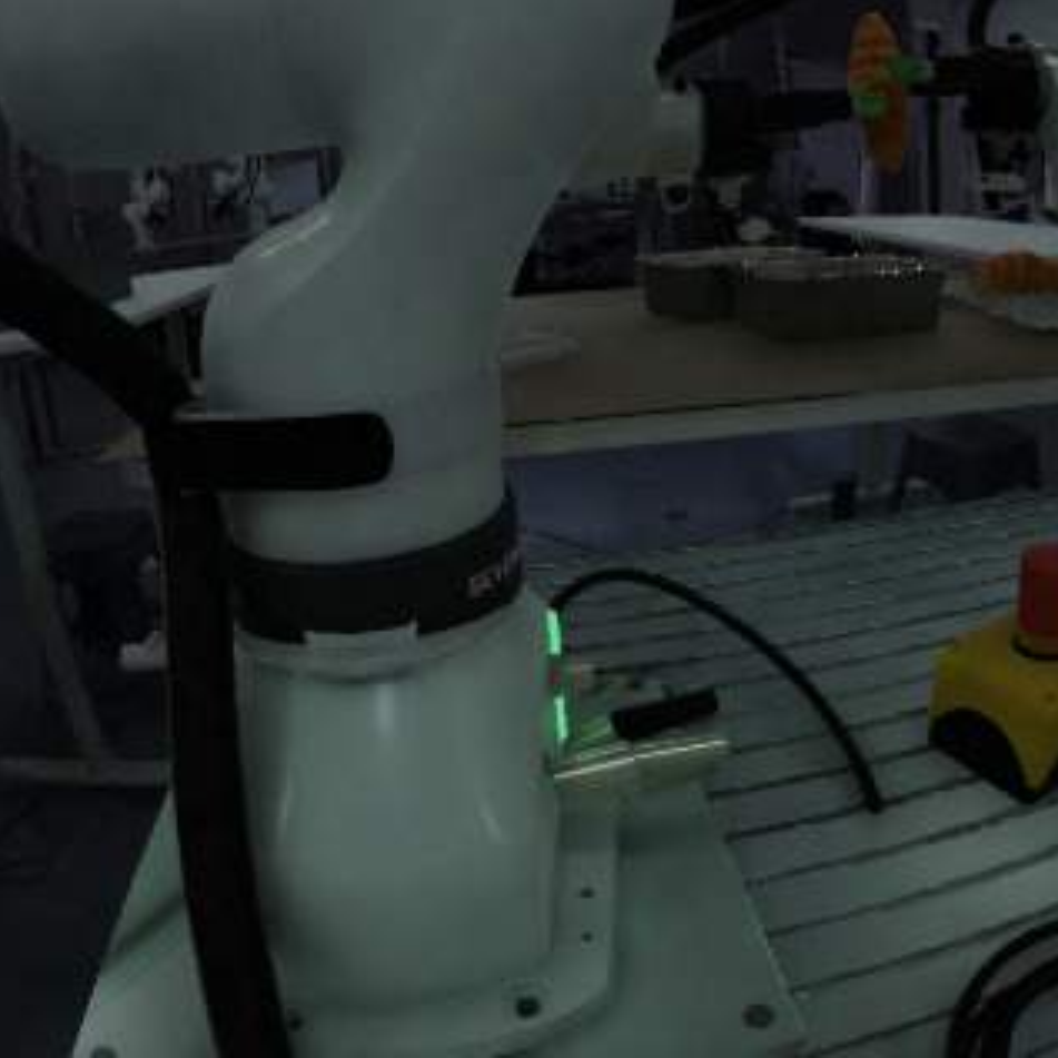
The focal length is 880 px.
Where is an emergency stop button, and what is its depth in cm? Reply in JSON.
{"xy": [1052, 692], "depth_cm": 32.6}
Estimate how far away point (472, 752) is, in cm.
27.0
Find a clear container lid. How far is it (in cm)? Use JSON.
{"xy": [532, 348], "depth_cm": 69.0}
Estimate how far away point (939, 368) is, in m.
0.620
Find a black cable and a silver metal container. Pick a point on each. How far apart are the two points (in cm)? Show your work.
Black cable: pixel (866, 789), depth: about 35.3 cm
Silver metal container: pixel (892, 292), depth: about 72.1 cm
Gap across the image: about 30.8 cm
Depth gap = 72.1 - 35.3 = 36.8 cm
Straight-line distance = sqrt(gap across the image^2 + depth gap^2) = sqrt(30.8^2 + 36.8^2) = 48.0 cm
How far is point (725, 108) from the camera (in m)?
0.702
